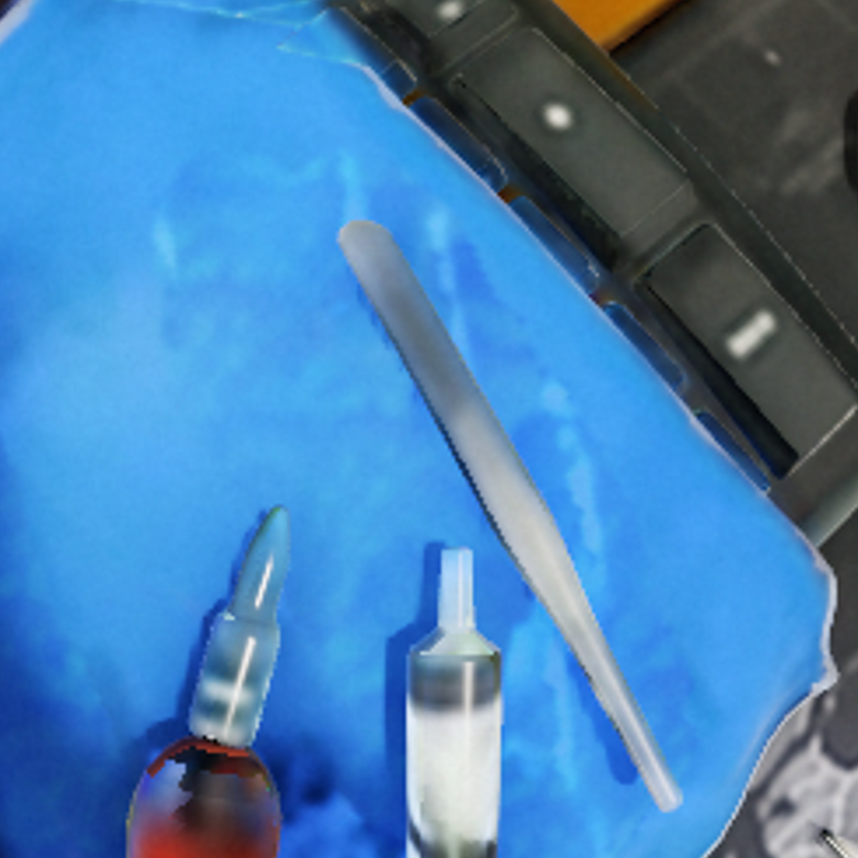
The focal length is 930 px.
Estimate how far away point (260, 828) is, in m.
0.10
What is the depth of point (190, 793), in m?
0.10
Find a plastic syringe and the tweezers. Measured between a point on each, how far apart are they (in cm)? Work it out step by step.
Plastic syringe: at (471, 663), depth: about 10.5 cm
Tweezers: at (527, 509), depth: about 11.1 cm
Gap in the image plane: about 1.9 cm
Depth gap = 11.1 - 10.5 = 0.6 cm
Straight-line distance = sqrt(gap in the image plane^2 + depth gap^2) = sqrt(1.9^2 + 0.6^2) = 2.0 cm
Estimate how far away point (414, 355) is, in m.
0.11
